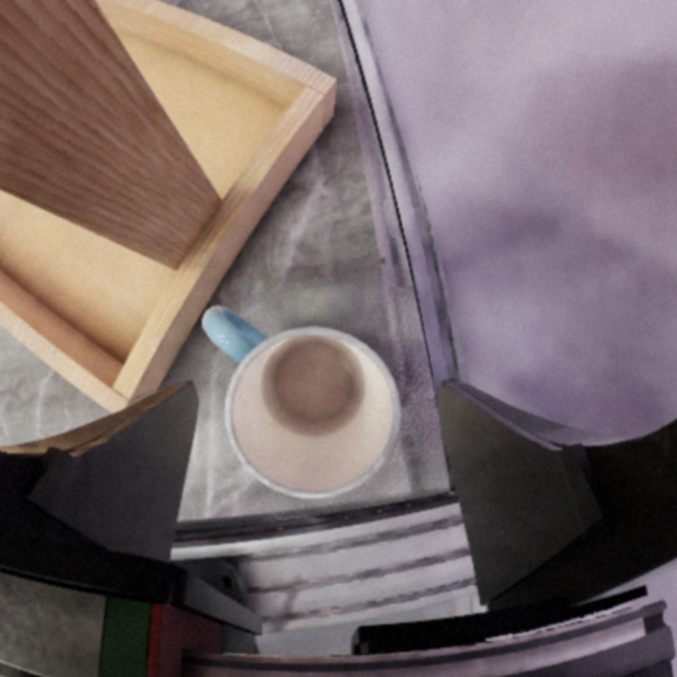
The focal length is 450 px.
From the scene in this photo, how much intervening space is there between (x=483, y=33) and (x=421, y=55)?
0.260 ft

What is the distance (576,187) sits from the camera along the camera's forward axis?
0.134 metres

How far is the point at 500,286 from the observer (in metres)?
0.220

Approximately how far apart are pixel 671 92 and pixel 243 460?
0.655 ft

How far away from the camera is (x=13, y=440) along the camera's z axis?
282 millimetres

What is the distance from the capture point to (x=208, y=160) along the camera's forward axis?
27.8cm

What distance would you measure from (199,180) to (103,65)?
0.342 ft

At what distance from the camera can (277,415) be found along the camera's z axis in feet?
0.907

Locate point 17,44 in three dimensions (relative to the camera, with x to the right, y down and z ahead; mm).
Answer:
(-63, -58, 58)

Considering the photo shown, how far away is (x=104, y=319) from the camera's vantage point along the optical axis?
11.00 inches

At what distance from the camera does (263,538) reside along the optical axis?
0.296 meters

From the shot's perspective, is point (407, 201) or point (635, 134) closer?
point (635, 134)

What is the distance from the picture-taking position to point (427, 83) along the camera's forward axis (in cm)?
22.9

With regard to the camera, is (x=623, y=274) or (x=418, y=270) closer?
(x=623, y=274)

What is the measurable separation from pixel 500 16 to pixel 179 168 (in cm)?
14.4

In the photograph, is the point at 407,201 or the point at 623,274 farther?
the point at 407,201

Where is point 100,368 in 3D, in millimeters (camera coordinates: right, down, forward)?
(-147, 18, 248)
